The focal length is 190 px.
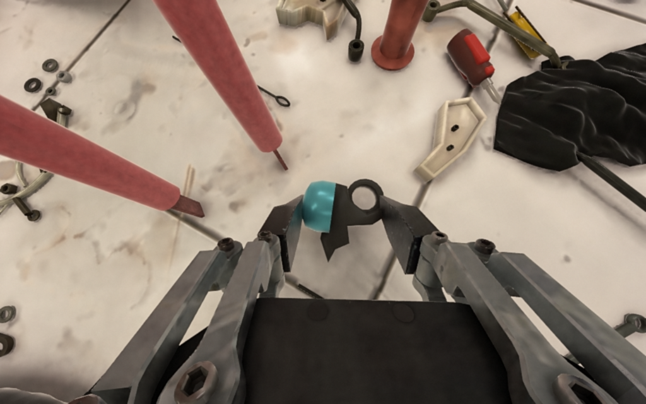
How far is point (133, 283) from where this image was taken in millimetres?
160

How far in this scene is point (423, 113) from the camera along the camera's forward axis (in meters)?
0.180

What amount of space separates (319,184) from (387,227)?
0.046 metres

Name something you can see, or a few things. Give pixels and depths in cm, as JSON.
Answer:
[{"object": "teal rounded cap", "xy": [327, 204], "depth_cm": 10.4}, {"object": "red grip", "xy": [400, 52], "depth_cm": 17.8}, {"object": "red handled screwdriver", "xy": [472, 71], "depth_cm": 17.1}, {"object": "cream bracket", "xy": [459, 116], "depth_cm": 16.9}]

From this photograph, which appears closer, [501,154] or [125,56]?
[501,154]

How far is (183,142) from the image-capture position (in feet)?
0.600

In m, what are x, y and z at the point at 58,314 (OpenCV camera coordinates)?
(-0.221, 0.094, 0.158)

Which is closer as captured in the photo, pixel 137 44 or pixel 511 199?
pixel 511 199

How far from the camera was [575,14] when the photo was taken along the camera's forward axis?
0.639ft

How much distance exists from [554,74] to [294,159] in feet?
0.822

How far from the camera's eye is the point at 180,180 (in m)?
0.176

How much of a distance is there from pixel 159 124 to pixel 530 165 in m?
0.350

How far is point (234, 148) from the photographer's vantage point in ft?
0.591

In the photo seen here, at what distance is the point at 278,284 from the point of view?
74 mm

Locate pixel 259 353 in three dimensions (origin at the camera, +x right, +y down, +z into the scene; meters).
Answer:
(-0.012, 0.029, 0.036)

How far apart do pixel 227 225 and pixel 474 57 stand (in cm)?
26.5

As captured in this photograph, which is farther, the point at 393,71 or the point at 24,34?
the point at 24,34

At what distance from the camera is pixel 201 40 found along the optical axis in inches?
2.94
